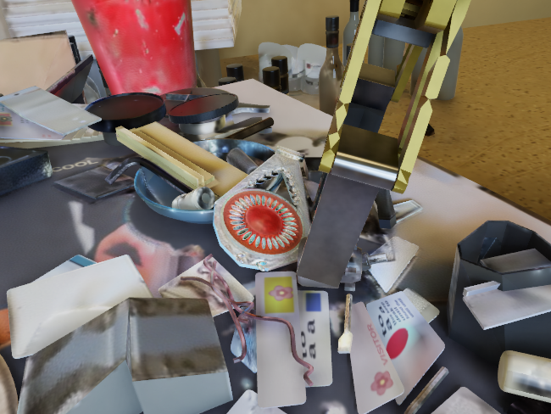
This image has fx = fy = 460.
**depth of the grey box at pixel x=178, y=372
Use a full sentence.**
The distance between the lens and the grey box at pixel x=178, y=372 is 19cm.

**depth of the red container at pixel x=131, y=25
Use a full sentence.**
The distance between the lens and the red container at pixel x=131, y=25 is 61cm.

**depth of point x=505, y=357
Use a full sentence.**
The distance between the lens and point x=505, y=357 is 20cm.

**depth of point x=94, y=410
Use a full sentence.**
The distance between the lens and point x=94, y=410 is 19cm.

